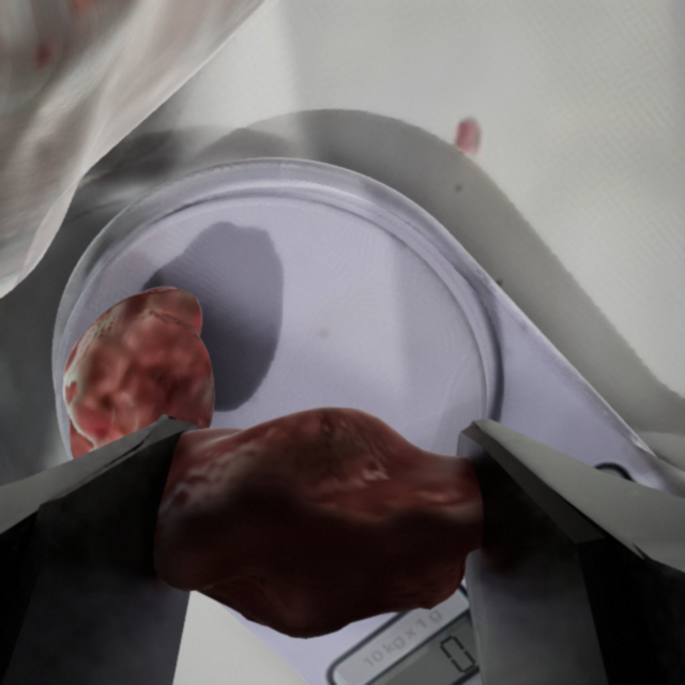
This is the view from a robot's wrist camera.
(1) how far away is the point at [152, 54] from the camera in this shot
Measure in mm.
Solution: Maybe 226 mm.
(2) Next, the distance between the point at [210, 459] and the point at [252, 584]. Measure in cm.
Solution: Close to 1.7 cm.
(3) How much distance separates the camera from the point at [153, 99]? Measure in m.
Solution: It's roughly 0.211 m from the lens.
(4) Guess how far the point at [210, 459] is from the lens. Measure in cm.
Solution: The camera is 9.3 cm from the point at [210, 459].
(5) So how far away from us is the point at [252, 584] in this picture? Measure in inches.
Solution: Depth: 3.8 in.
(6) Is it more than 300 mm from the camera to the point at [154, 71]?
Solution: no
